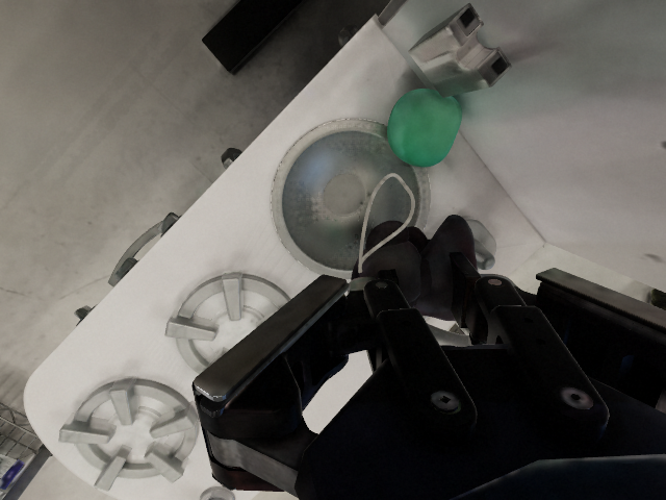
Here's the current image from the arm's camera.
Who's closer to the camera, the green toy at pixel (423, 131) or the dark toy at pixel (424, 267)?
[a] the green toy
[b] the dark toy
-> [b]
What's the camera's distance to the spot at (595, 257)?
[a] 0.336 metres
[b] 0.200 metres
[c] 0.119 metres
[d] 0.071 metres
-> [a]
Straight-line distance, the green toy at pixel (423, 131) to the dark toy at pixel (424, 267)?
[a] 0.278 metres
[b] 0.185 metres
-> [b]
